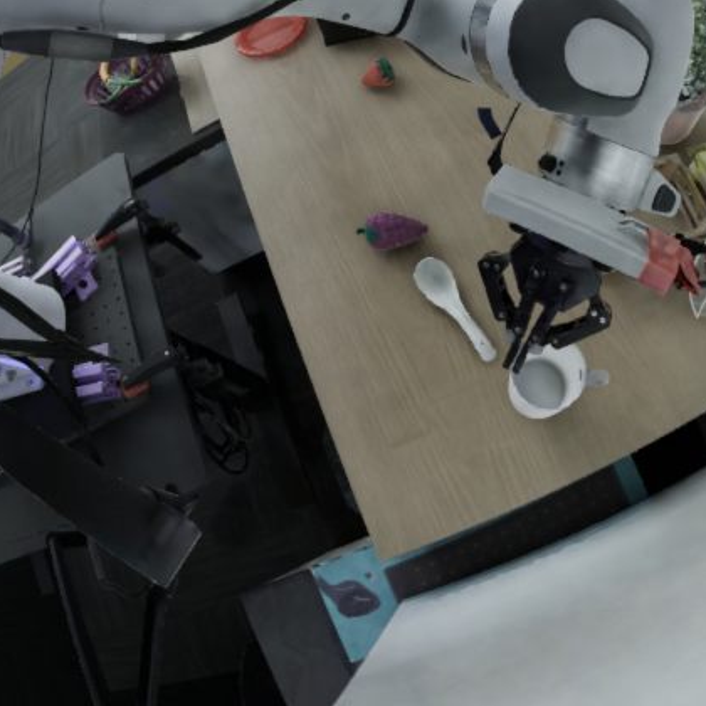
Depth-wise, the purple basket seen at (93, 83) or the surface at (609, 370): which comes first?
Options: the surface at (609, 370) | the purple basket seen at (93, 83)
the surface at (609, 370)
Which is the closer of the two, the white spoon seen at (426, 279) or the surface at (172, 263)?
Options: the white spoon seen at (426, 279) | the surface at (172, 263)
the white spoon seen at (426, 279)
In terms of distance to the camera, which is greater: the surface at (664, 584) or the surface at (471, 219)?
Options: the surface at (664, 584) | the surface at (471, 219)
the surface at (471, 219)
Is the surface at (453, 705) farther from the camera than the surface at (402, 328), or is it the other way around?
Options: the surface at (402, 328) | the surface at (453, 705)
the surface at (402, 328)
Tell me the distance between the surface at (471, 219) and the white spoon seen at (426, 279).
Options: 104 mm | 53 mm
104 mm
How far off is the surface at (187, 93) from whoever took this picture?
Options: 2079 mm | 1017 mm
1017 mm
